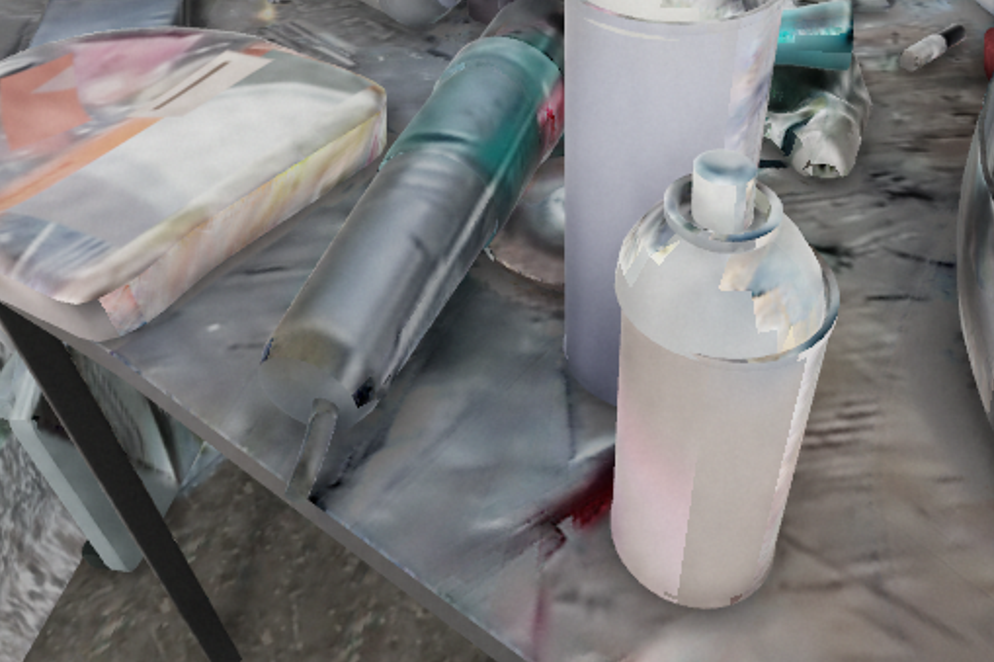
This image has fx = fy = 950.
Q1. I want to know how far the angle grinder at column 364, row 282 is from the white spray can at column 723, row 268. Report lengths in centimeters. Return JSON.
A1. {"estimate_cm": 16.6}

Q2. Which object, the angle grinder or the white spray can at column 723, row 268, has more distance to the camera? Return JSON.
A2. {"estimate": "angle grinder"}

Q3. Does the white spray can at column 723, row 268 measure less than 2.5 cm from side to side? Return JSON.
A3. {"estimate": false}

